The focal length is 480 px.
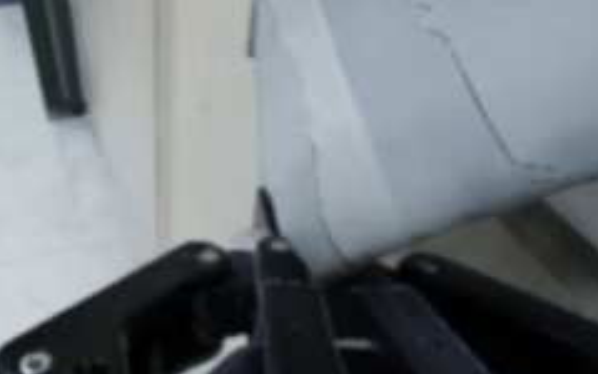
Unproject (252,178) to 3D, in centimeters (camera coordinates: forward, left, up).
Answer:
(32.1, 3.3, 0.6)

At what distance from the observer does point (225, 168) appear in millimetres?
363

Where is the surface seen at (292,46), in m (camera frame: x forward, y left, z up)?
(0.142, 0.004, 0.040)

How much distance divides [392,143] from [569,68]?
0.098 feet

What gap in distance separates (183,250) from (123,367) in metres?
0.039

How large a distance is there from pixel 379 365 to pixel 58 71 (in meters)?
1.230

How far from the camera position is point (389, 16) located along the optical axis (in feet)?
0.340

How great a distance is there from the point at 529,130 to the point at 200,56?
0.316m

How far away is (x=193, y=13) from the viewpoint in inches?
13.85

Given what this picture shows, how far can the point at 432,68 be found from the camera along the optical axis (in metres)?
0.090

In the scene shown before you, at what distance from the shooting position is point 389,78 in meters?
0.100

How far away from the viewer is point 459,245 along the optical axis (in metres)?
0.181

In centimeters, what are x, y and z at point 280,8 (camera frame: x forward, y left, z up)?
(15.2, 0.8, 5.4)

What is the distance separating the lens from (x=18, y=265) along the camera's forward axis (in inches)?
35.38

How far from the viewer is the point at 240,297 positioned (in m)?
0.113

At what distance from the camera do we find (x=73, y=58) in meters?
1.106
